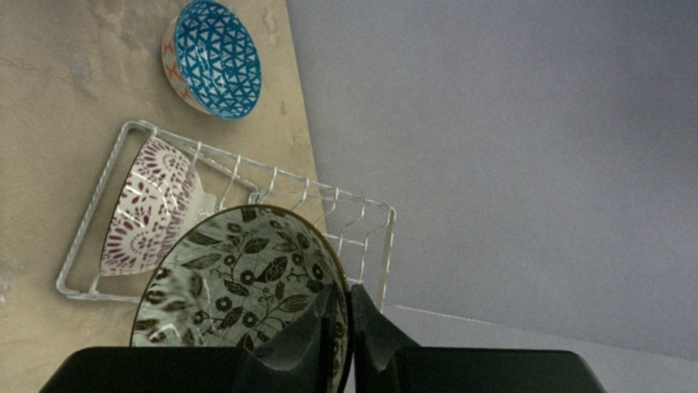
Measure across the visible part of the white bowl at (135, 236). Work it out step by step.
Real span ≈ 9.5 cm
Edge pixels: (129, 273), (187, 159)
Span in the image = √((187 - 129)² + (273 - 159)²) = 128 px
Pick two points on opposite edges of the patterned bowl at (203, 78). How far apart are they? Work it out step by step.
Real span ≈ 11.7 cm
Edge pixels: (173, 21), (256, 104)
Span in the image = √((256 - 173)² + (104 - 21)²) = 117 px
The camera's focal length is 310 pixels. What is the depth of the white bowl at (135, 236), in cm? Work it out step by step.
Distance from the camera = focal length · real span / span in the image = 310 · 9.5 / 128 = 23.0 cm
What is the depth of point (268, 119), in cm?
49.1
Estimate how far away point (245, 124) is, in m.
0.446
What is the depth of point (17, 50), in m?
0.229
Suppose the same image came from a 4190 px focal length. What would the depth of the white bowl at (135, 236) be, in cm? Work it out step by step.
Distance from the camera = focal length · real span / span in the image = 4190 · 9.5 / 128 = 311.0 cm
